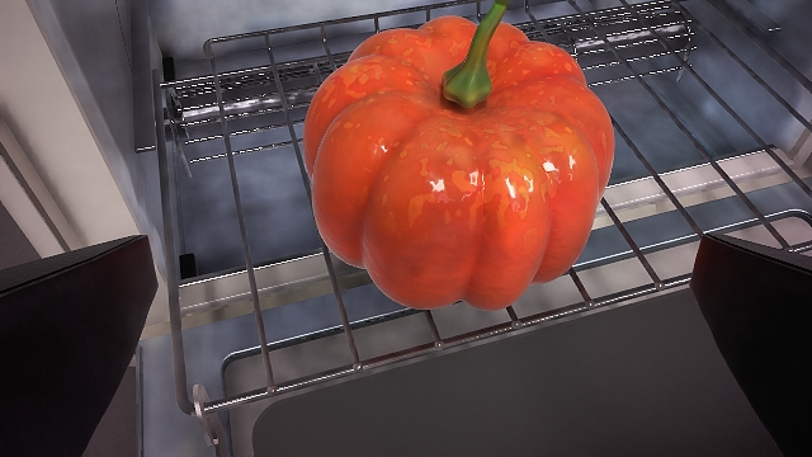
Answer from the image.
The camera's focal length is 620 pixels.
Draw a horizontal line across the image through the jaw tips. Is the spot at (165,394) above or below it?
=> In the image, the spot at (165,394) is below the jaw tips.
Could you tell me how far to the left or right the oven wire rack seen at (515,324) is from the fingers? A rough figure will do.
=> About 1 in right, I think.
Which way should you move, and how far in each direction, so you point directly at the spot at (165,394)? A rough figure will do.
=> Roughly 3 in left and 3 in down.
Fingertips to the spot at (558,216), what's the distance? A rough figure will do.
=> About 2 in from the spot at (558,216).
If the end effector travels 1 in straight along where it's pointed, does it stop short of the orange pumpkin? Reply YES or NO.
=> YES
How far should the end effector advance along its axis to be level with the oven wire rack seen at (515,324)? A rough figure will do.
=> 2 in from the fingertips.
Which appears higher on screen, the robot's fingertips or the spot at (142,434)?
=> In the photo, the robot's fingertips appear higher than the spot at (142,434).
